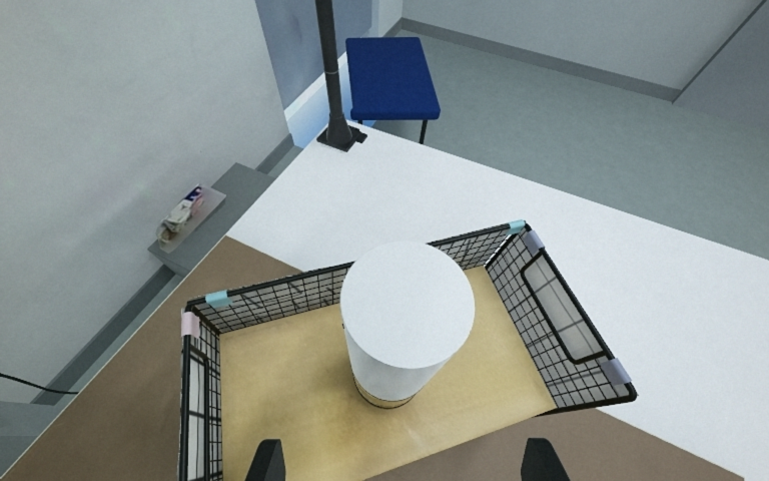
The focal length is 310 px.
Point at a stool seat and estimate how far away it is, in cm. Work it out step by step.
Location: (391, 81)
Opposite edges: (351, 93), (434, 88)
Span in pixels = √((434 − 351)² + (93 − 88)²) = 83 px
Real span ≈ 36.0 cm
Distance from the camera = focal length × real span / span in pixels = 310 × 36.0 / 83 = 134.5 cm
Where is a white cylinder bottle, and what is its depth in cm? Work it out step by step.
Location: (424, 303)
Opposite edges: (348, 271), (444, 363)
Span in pixels = √((444 − 348)² + (363 − 271)²) = 133 px
Real span ≈ 5.4 cm
Distance from the camera = focal length × real span / span in pixels = 310 × 5.4 / 133 = 12.6 cm
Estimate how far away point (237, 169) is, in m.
1.344
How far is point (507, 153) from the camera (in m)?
1.772
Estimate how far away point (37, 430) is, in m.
0.539
